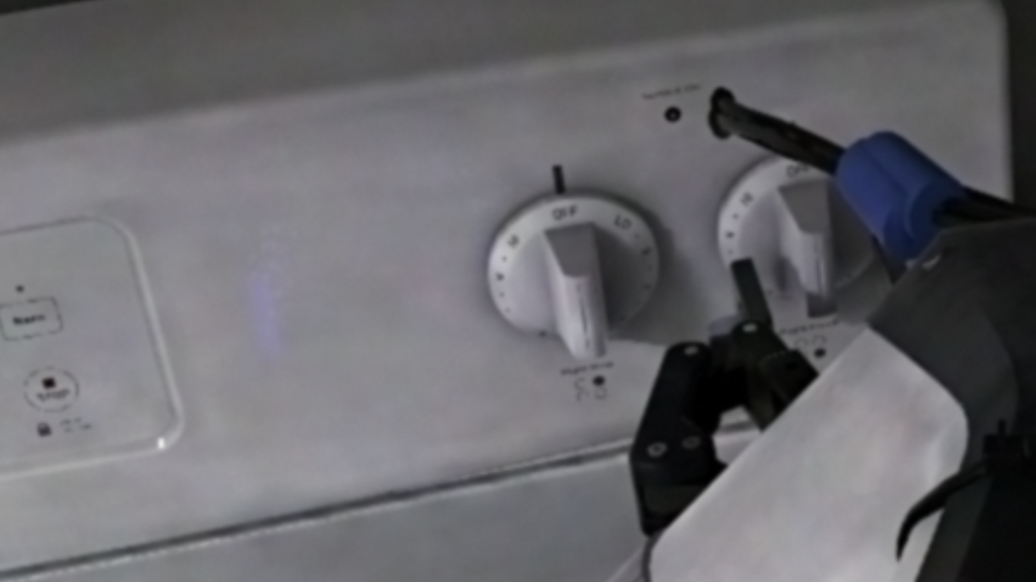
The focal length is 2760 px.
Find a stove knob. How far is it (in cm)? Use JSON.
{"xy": [585, 276], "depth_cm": 82.4}
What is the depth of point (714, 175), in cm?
84.5
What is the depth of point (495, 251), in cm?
84.5
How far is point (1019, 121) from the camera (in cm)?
101.8
